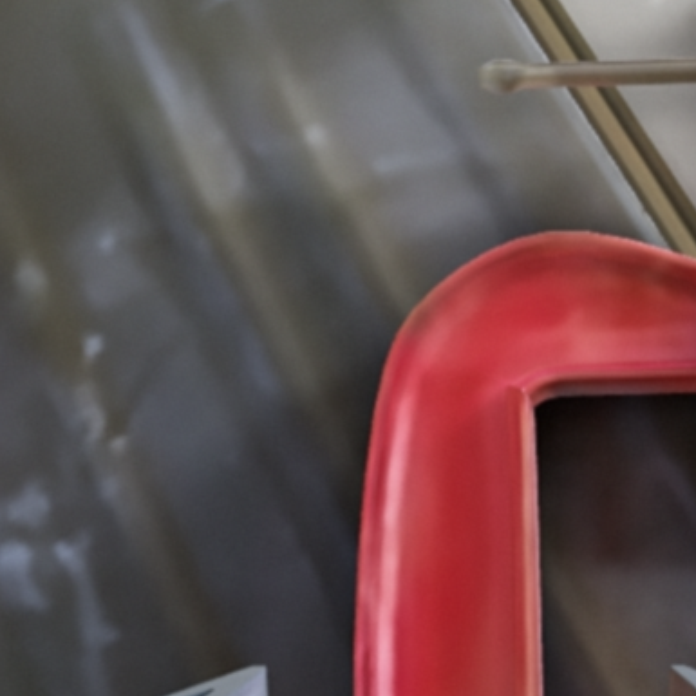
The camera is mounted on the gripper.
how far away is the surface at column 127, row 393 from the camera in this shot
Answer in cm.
18.4 cm

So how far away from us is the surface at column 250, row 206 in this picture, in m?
0.190 m

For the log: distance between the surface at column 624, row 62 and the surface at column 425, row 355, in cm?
5.6 cm

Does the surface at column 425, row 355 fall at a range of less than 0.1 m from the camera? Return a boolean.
false

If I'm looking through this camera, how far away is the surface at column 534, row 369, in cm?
15.8 cm

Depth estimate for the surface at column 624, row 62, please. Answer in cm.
16.5 cm

